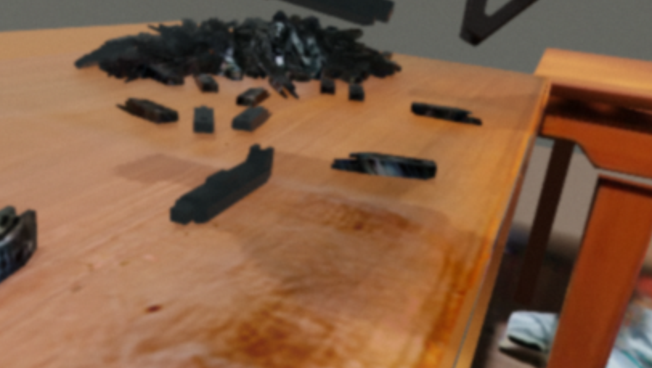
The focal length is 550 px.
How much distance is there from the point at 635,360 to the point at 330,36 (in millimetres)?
875

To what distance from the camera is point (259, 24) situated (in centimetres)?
68.1

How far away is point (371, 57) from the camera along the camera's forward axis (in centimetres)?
58.4

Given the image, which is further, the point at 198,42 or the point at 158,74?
the point at 198,42

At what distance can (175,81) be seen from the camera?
444 millimetres

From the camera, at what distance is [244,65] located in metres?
0.517

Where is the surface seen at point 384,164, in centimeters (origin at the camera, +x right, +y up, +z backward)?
(3.2, 1.1, -30.3)

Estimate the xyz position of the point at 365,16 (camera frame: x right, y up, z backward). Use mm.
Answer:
(17, 72, -237)

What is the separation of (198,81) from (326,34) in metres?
0.193

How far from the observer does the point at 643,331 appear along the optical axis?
112.7cm

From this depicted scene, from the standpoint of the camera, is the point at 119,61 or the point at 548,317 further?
the point at 548,317

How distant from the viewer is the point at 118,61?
46.6cm

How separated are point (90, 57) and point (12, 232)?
1.150 feet

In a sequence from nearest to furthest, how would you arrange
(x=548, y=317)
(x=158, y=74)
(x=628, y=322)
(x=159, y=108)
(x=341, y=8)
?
(x=341, y=8), (x=159, y=108), (x=158, y=74), (x=548, y=317), (x=628, y=322)

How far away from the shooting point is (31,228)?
189 millimetres

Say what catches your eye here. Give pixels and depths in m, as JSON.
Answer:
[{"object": "small dark clip", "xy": [402, 167], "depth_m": 0.303}]

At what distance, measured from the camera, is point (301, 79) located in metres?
0.511
